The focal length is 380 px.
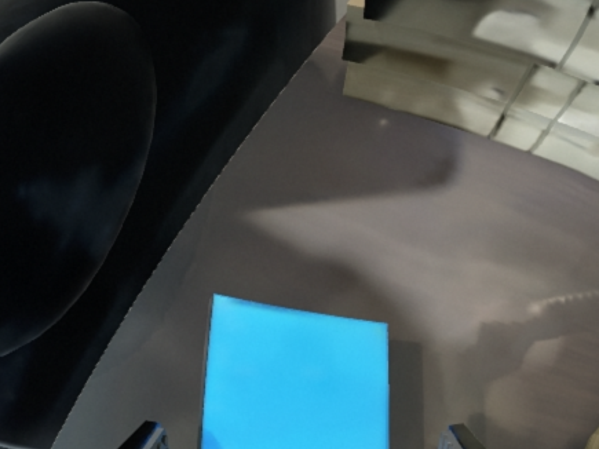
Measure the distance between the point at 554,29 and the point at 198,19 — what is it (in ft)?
0.695

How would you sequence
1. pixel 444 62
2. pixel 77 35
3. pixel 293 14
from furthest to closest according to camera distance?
pixel 293 14 > pixel 444 62 > pixel 77 35

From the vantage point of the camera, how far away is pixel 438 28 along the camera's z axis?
0.562ft

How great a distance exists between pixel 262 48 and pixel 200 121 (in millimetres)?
96

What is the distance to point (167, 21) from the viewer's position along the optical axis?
0.680 ft

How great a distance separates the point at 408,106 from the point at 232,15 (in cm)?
14.3

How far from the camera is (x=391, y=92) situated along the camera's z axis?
24.9cm

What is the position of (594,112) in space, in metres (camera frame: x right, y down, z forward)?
(0.184, -0.068, 0.182)

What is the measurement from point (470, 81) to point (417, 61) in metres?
0.035

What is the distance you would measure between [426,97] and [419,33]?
2.22 inches

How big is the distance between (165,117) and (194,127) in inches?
1.29

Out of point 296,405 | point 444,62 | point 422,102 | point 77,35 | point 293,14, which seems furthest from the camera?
point 293,14

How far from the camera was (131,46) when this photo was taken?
7.06 inches

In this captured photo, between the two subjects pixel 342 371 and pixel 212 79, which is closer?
pixel 342 371

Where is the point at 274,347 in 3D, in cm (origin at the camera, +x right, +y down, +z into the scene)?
(-0.9, 4.3, 13.0)

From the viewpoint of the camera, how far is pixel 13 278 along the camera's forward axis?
0.120 meters

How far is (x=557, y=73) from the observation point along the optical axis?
174 millimetres

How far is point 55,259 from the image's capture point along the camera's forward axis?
134 millimetres

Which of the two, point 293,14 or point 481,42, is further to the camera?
point 293,14

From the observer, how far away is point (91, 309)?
0.194 meters

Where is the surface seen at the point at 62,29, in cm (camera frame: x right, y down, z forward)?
(-12.3, -9.7, 15.2)

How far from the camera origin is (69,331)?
181mm

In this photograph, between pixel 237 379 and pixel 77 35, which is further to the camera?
pixel 77 35
